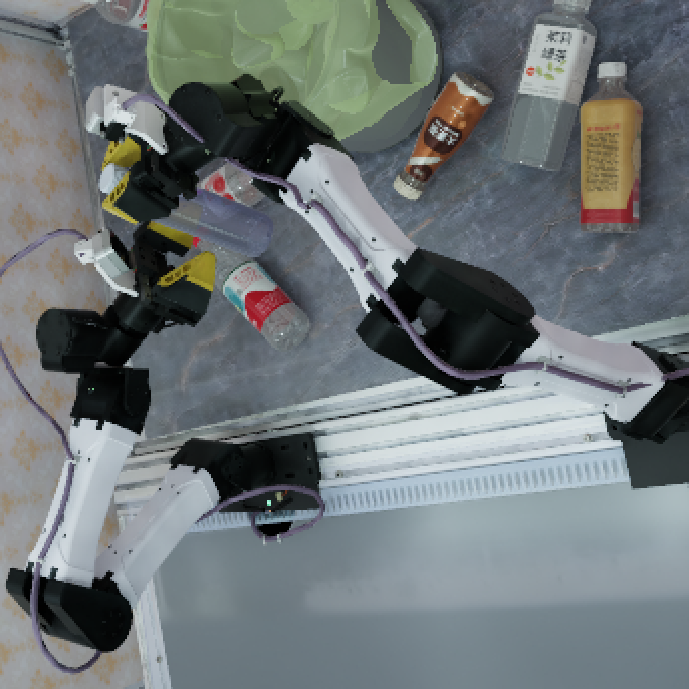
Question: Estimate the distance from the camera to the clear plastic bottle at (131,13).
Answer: 130 centimeters

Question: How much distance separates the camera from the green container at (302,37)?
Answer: 125 centimeters

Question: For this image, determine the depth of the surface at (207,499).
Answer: 128 centimeters

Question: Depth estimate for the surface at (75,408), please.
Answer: 116 centimeters

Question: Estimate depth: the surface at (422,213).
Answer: 127 centimeters

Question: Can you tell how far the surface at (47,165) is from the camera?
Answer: 161 centimeters

